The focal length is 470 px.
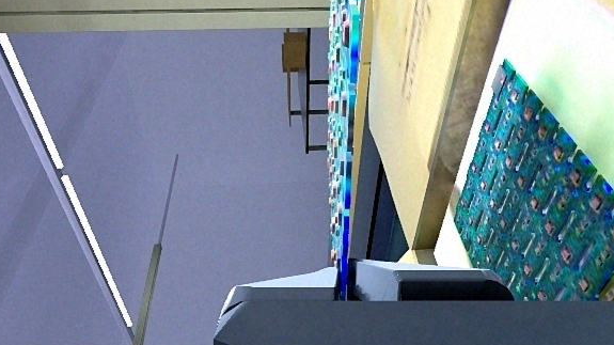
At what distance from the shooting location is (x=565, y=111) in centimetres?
22.0

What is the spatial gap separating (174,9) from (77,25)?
0.717 feet

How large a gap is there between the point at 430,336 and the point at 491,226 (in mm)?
245

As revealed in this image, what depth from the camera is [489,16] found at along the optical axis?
0.282 m

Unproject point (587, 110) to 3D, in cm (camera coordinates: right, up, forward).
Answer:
(12.2, 2.7, 20.4)

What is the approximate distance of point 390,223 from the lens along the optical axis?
1349 millimetres

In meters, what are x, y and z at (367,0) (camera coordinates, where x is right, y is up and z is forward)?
(0.105, 0.295, 0.810)

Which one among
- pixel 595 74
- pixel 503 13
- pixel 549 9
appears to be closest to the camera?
pixel 595 74

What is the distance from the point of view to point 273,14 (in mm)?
1068

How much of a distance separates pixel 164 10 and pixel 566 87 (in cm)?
100.5

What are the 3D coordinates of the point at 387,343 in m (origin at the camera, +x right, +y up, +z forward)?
(0.012, -0.026, 0.071)

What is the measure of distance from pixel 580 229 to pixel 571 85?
65mm

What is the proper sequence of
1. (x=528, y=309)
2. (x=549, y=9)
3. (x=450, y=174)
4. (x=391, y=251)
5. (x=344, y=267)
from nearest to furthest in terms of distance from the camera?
(x=528, y=309) → (x=344, y=267) → (x=549, y=9) → (x=450, y=174) → (x=391, y=251)

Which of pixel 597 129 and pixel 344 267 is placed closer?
pixel 344 267

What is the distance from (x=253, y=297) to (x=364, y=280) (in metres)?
0.043

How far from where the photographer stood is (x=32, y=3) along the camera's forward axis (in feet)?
3.333

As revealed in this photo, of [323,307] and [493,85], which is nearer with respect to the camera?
[323,307]

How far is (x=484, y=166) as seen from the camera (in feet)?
1.012

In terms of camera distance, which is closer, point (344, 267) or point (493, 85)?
point (344, 267)

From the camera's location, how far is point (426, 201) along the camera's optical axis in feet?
1.260

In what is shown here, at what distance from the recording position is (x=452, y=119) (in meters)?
0.331

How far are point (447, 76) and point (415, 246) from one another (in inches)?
6.59

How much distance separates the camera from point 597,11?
6.40 inches
